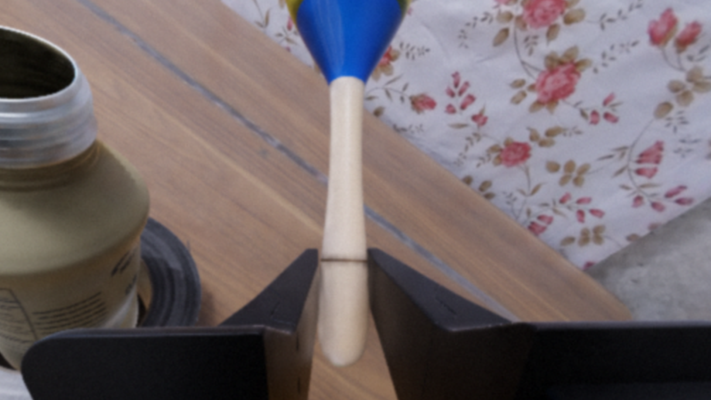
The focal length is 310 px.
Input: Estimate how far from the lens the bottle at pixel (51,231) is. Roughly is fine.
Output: 8 cm
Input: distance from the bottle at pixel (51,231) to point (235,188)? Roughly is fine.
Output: 24 cm
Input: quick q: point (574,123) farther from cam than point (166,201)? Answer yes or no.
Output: yes
